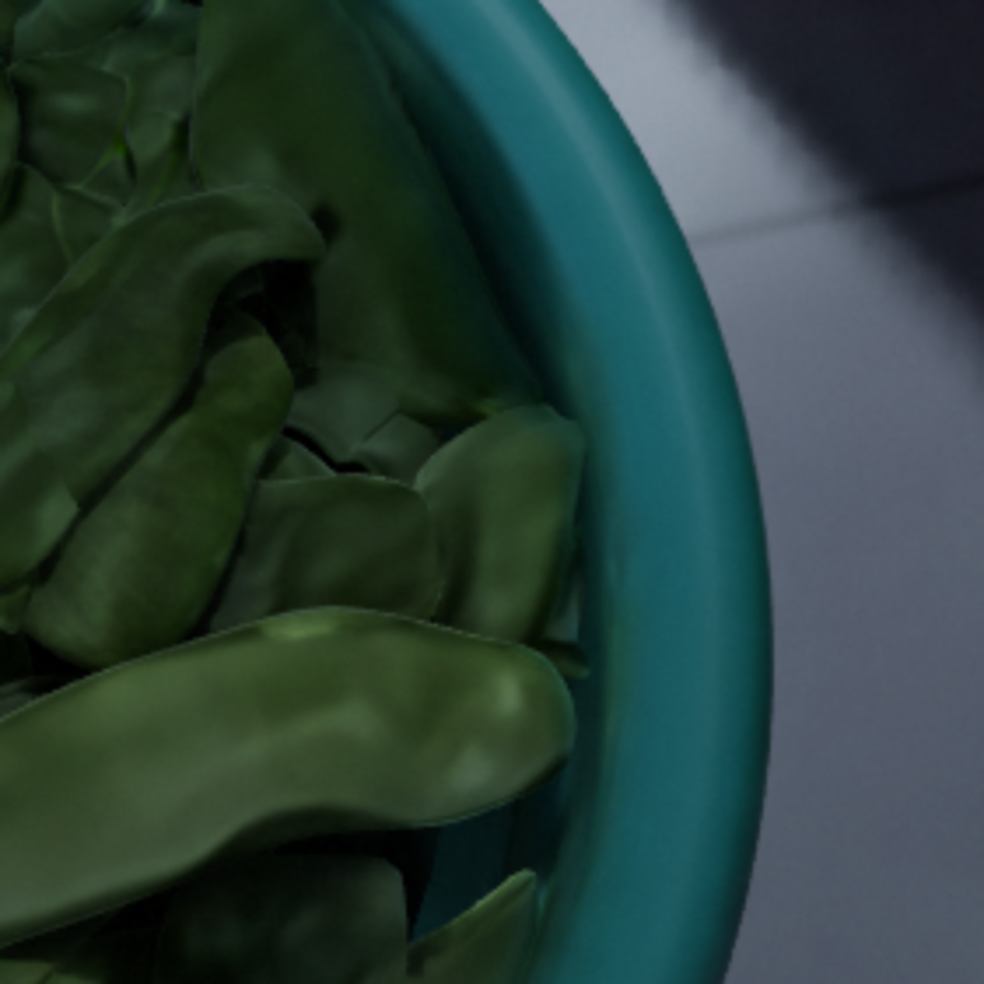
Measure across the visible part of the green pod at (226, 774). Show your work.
Real size ≈ 3.9 cm
Edge pixels: (189, 641), (249, 854)
Apparent size = √((249 − 189)² + (854 − 641)²) = 221 px
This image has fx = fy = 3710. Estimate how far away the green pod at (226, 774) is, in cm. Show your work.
Depth = focal length × real size ÷ apparent size = 3710 × 3.9 ÷ 221 = 65.5 cm
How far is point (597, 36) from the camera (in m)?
0.852
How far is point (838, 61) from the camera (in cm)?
84.9
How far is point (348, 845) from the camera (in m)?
0.669
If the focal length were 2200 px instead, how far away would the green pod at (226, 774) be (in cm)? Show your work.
Depth = focal length × real size ÷ apparent size = 2200 × 3.9 ÷ 221 = 38.8 cm
